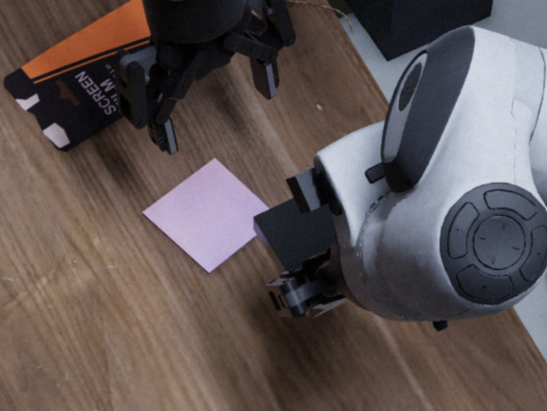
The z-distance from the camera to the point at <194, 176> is 1.63 m.
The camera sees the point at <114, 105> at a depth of 1.66 m.
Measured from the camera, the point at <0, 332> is 1.56 m away.
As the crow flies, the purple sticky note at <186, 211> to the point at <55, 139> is 0.13 m.
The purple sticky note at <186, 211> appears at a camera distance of 1.61 m.
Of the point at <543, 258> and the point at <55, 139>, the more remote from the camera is the point at <55, 139>.
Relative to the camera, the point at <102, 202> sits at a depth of 1.62 m.
